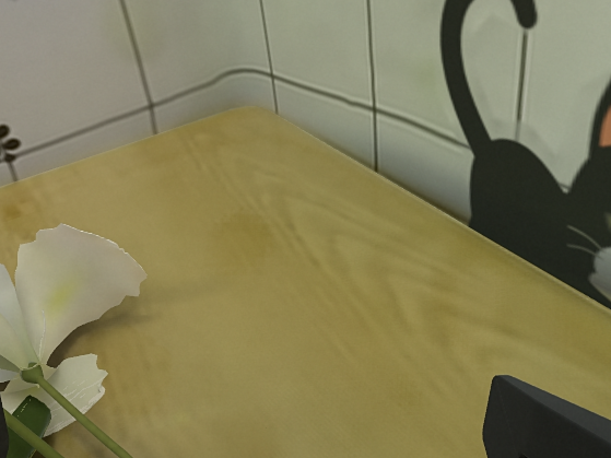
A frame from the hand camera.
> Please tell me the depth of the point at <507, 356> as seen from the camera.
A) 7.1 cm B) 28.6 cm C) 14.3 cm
B)
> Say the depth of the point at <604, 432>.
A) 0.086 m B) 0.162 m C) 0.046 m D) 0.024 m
A)
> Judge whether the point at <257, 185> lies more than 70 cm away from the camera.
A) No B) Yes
A)
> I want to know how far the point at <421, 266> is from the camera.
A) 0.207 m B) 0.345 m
B)
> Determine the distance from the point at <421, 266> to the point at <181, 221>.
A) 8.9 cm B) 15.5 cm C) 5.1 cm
B)
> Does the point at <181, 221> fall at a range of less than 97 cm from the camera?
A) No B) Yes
B)
